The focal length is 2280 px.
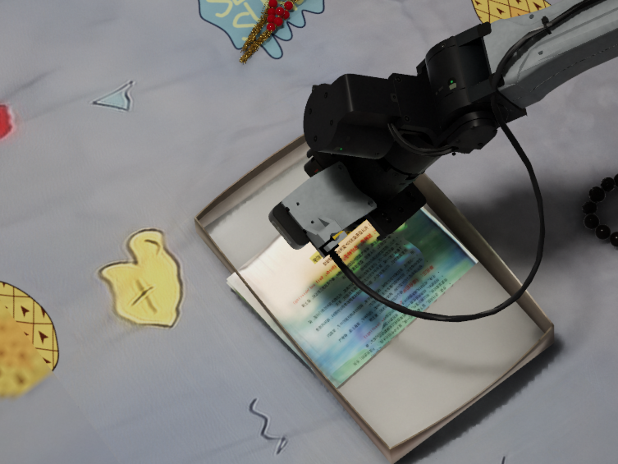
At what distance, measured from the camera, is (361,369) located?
6.684 ft

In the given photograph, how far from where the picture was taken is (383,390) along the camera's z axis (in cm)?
202.7

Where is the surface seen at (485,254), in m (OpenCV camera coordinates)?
(0.159, 0.020, 2.053)

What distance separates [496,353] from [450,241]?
117 mm

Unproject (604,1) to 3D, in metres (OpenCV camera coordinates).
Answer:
(0.233, -0.182, 1.801)

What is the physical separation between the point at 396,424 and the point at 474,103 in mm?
327

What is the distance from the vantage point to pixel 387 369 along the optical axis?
6.678 feet

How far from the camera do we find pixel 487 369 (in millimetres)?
2028

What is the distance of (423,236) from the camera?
2087mm

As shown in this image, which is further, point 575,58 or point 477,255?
point 477,255

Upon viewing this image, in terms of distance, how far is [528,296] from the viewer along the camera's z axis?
2.019 meters

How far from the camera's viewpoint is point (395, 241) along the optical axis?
208.7 cm

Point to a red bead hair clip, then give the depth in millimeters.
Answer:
(282, 14), 2190 millimeters

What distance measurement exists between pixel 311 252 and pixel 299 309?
5.5cm

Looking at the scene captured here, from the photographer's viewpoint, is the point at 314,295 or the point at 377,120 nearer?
the point at 377,120

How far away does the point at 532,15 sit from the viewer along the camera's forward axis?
6.023 feet

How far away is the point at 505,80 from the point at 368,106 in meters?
0.114

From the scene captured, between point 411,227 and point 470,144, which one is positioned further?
point 411,227
